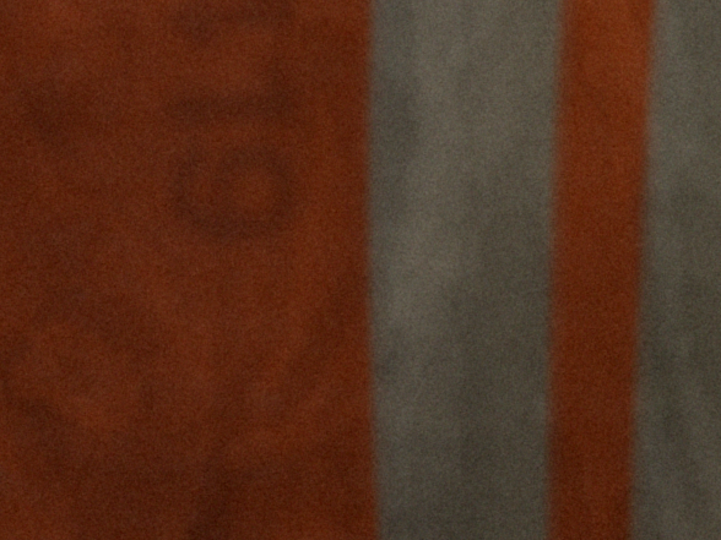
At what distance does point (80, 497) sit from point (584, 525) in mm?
41

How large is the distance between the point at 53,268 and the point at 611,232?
44 mm

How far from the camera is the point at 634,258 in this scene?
0.07 meters

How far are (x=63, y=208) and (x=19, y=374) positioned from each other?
0.01 metres

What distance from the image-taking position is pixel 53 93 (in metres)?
0.08

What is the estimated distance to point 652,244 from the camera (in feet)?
0.23

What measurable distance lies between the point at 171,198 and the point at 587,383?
34mm

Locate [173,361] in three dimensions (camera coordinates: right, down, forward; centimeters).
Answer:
(-1.5, 0.7, 7.6)

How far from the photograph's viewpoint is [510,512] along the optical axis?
0.240 feet

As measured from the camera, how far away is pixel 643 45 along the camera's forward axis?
6.8cm

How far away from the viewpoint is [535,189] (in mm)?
69

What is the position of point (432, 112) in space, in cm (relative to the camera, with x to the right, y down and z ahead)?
(0.5, -1.1, 6.8)

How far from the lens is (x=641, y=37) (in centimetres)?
6.8

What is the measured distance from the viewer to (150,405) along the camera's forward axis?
0.252 ft

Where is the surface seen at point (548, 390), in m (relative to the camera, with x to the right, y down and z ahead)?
(0.014, 0.009, 0.072)

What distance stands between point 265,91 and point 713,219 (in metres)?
0.03

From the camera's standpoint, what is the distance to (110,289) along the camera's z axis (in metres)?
0.08

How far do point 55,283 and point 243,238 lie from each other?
18mm
